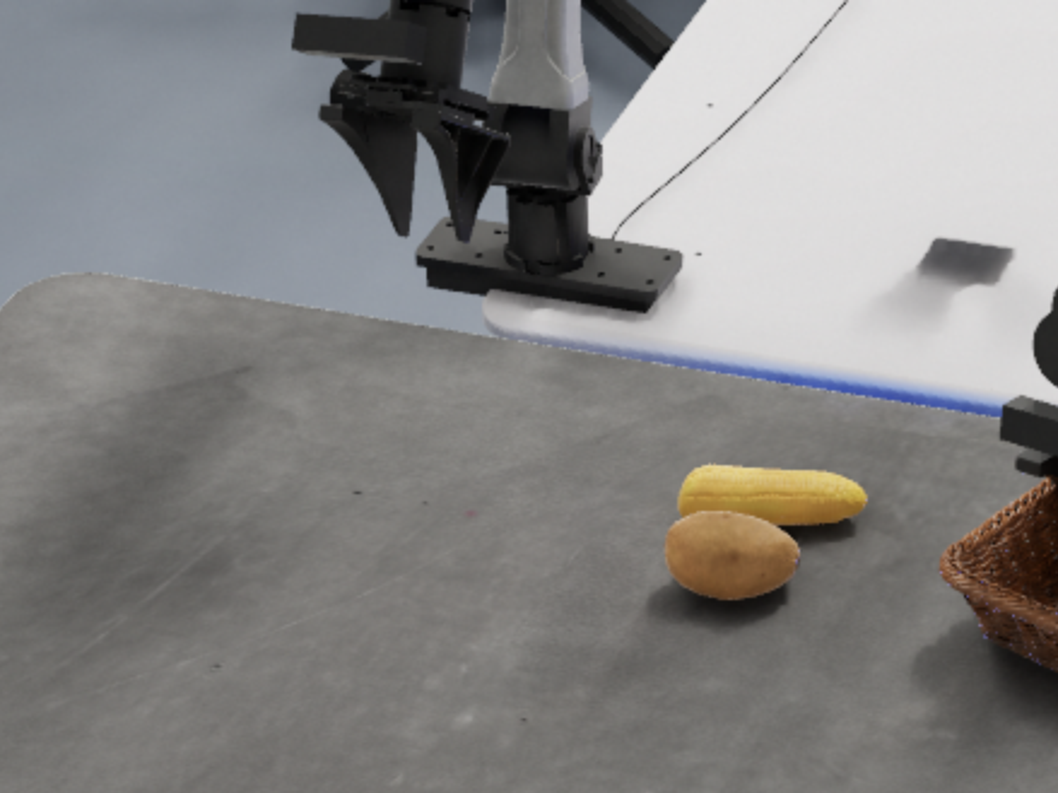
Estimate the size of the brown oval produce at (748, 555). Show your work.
Physical size ≈ 9.3 cm
Opposite edges: (665, 555), (799, 555)
Size in pixels = 799 - 665 = 134 px
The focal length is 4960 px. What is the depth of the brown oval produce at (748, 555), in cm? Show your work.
Depth = focal length · physical size / size in pixels = 4960 · 9.3 / 134 = 344.2 cm
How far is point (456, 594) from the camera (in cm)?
346.5
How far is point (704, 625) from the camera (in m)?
3.433
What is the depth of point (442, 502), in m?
3.570
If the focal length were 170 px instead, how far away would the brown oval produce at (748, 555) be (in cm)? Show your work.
Depth = focal length · physical size / size in pixels = 170 · 9.3 / 134 = 11.8 cm
